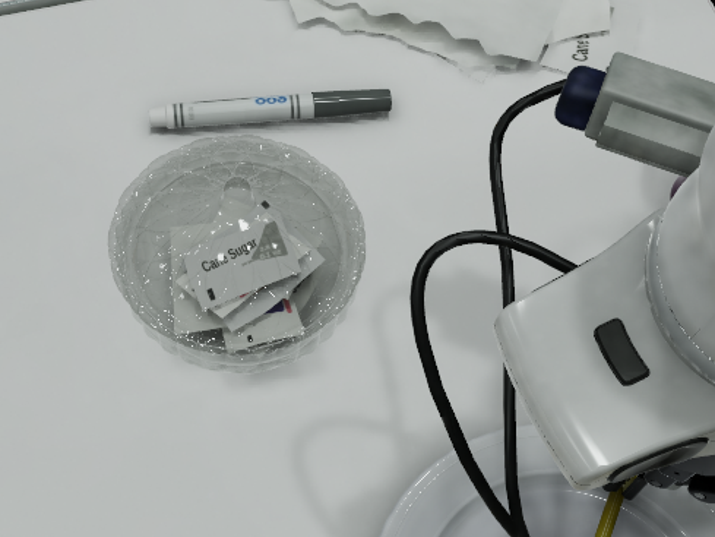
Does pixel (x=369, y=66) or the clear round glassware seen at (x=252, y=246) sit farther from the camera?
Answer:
pixel (x=369, y=66)
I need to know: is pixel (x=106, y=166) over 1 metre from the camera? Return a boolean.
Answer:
false
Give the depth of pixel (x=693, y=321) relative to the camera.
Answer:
0.366 metres
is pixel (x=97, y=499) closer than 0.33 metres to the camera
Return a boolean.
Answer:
false
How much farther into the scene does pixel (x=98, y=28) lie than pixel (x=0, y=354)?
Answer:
0.115 metres
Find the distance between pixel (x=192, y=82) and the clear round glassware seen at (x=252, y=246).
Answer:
0.188 metres
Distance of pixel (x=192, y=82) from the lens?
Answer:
0.711 metres
